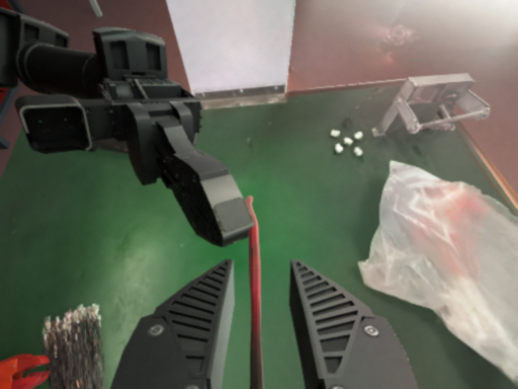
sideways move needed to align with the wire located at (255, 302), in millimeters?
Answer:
left by 4 mm
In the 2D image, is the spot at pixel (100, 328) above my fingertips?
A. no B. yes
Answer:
A. no
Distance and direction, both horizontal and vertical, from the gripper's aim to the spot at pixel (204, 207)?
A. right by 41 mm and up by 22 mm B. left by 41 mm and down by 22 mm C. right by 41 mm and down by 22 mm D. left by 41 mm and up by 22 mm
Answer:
D. left by 41 mm and up by 22 mm
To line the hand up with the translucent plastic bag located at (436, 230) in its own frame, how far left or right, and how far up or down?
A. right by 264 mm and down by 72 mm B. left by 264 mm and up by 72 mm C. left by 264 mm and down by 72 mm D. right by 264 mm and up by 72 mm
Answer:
A. right by 264 mm and down by 72 mm
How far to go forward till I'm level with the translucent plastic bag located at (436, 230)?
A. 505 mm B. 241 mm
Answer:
B. 241 mm
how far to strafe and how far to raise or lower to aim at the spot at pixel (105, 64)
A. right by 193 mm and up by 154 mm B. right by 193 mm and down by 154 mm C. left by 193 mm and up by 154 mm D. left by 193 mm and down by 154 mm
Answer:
C. left by 193 mm and up by 154 mm
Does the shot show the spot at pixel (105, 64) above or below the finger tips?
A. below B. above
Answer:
B. above
